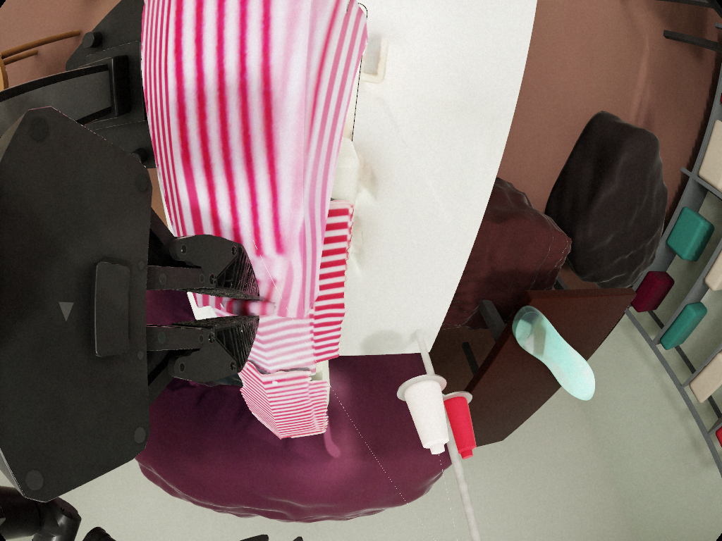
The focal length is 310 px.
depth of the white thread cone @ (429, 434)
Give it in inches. 17.2
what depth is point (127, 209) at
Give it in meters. 0.061
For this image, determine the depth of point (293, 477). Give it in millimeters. 759
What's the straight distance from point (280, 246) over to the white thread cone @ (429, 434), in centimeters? 40.8
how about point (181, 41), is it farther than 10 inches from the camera no
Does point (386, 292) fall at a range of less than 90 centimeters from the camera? yes
